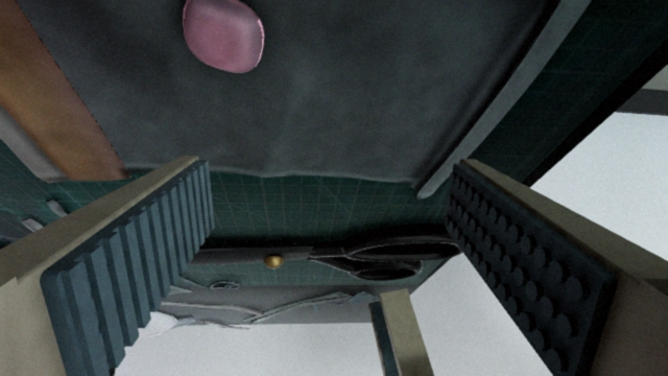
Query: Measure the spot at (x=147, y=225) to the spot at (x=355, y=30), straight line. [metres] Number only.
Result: 0.082
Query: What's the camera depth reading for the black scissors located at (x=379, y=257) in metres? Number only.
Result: 0.246
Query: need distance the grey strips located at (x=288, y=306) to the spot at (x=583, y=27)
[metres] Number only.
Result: 0.371
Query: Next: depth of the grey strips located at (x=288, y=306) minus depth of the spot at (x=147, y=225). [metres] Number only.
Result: 0.345
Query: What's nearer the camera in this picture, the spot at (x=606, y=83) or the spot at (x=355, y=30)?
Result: spot at (x=355, y=30)
